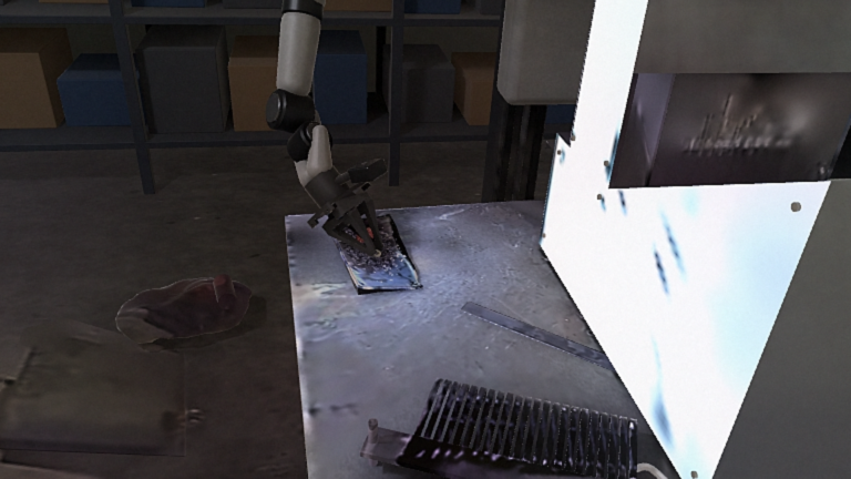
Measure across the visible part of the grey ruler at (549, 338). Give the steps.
True size ≈ 21.7 cm
Edges: (464, 305), (612, 363)
Size in the image = sqrt((612 - 464)^2 + (363 - 305)^2) = 159 px
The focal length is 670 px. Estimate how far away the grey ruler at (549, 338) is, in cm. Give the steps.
Depth = focal length * true size / size in the image = 670 * 21.7 / 159 = 91.4 cm
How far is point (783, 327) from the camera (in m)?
0.569
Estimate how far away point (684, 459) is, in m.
0.709
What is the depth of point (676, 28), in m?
0.765
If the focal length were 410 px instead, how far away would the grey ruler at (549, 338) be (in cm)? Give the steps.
Depth = focal length * true size / size in the image = 410 * 21.7 / 159 = 56.0 cm
